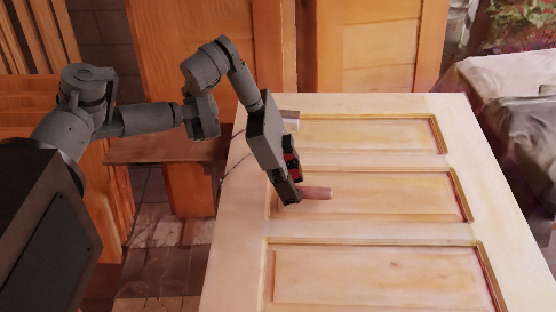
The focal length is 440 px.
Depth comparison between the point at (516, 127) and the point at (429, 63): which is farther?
The point at (429, 63).
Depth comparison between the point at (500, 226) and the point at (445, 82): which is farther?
The point at (445, 82).
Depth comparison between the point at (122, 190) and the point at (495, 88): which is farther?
The point at (122, 190).
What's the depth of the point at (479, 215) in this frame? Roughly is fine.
1.2 metres.
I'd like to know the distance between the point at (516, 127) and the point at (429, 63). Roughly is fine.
0.7 metres.
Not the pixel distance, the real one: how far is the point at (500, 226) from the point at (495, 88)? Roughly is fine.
0.7 metres.
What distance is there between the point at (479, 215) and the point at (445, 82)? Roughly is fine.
0.8 metres.
